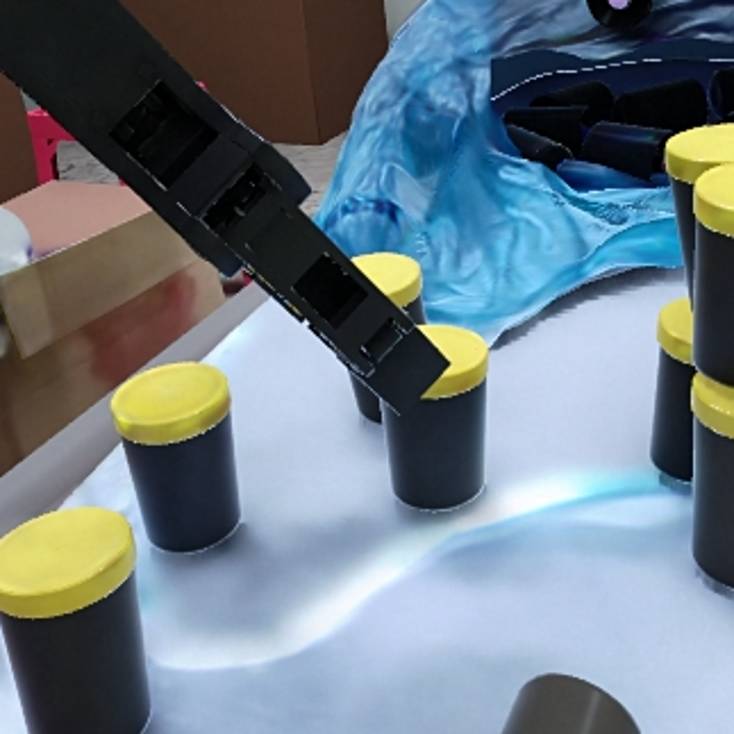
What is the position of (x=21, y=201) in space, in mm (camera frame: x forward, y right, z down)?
(1959, -646, -311)

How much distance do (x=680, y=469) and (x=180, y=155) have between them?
171 mm

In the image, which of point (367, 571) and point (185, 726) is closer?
point (185, 726)

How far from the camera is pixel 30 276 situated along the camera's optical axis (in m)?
1.470

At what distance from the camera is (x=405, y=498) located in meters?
0.304

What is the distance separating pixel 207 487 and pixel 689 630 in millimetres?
131

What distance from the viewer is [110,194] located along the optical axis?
193.4 centimetres

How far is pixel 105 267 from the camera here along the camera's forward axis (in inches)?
62.79

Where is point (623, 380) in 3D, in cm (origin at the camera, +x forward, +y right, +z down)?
(35.9, 8.9, 0.5)

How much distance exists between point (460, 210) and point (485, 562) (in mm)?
209

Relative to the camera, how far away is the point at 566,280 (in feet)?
1.356

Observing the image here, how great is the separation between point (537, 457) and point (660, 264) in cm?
14.0

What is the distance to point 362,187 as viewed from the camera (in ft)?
1.409

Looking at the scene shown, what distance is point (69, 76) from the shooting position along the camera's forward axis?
197mm

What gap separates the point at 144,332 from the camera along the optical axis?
70.57 inches

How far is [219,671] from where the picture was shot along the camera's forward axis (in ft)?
0.856

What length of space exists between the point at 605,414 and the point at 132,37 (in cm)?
20.4

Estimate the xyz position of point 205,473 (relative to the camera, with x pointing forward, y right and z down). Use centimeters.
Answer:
(28.5, -4.4, 2.9)

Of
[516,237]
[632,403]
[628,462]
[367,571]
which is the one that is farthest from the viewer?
[516,237]

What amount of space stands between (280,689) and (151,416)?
7.7cm

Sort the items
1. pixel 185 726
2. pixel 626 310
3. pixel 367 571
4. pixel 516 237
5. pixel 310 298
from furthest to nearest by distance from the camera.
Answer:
pixel 516 237, pixel 626 310, pixel 367 571, pixel 185 726, pixel 310 298

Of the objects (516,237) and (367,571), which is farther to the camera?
(516,237)

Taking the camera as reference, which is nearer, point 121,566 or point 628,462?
point 121,566
